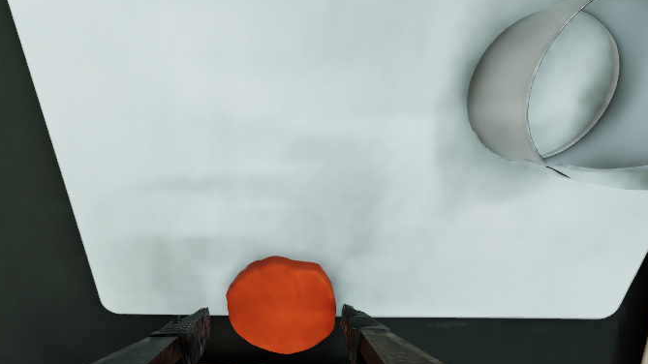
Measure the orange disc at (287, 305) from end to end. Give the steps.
Actual span ≈ 5.6 cm
Edges: (225, 294), (335, 315)
Apparent span = √((335 - 225)² + (315 - 294)²) = 112 px
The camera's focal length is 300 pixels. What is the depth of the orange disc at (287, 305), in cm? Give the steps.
Depth = focal length × actual span / apparent span = 300 × 5.6 / 112 = 15.0 cm
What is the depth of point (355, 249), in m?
0.145
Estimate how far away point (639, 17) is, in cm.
9.6
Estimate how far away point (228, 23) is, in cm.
10.9
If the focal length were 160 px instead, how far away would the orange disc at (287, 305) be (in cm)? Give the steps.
Depth = focal length × actual span / apparent span = 160 × 5.6 / 112 = 8.0 cm
